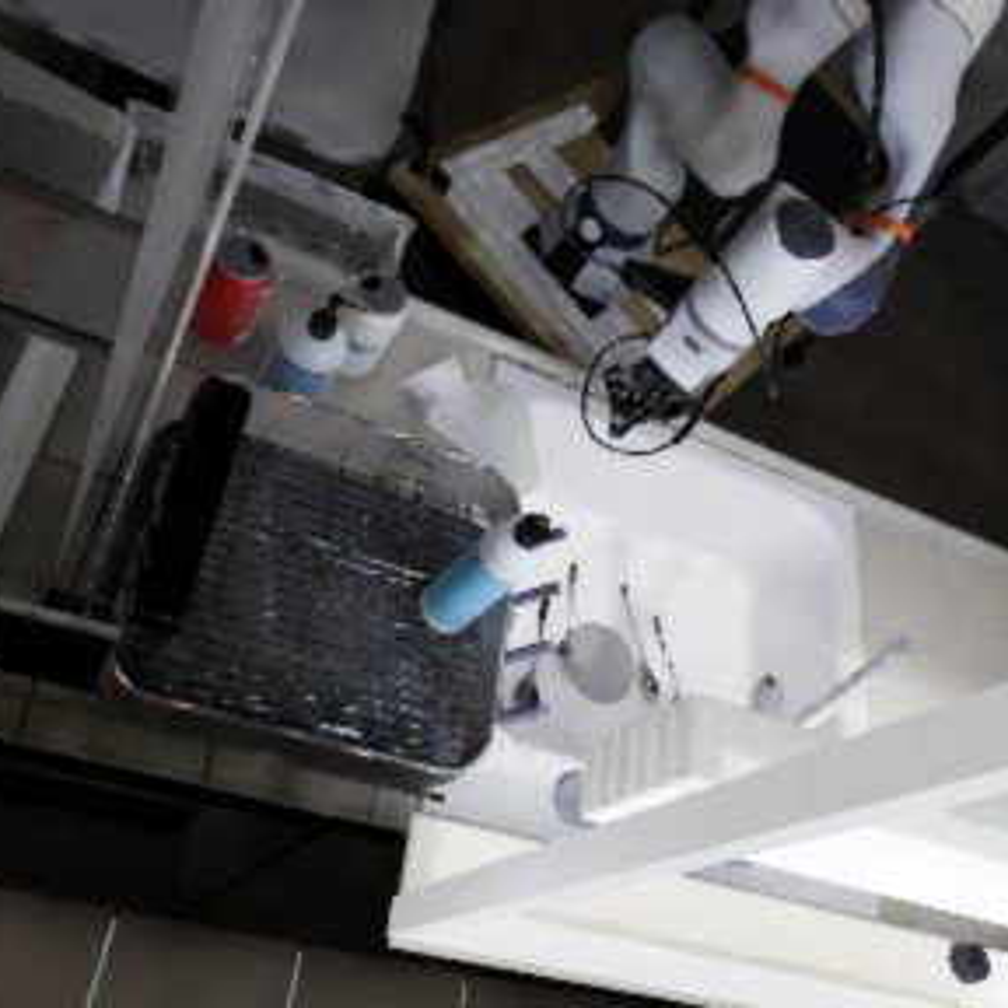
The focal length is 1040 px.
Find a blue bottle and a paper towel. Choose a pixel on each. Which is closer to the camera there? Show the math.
Blue bottle: at (474, 565), depth ≈ 89.4 cm
Paper towel: at (502, 446), depth ≈ 119.7 cm
Comparison: 89.4 < 119.7
Answer: blue bottle
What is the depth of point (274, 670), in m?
0.935
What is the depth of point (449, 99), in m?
2.811
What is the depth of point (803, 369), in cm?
302.8
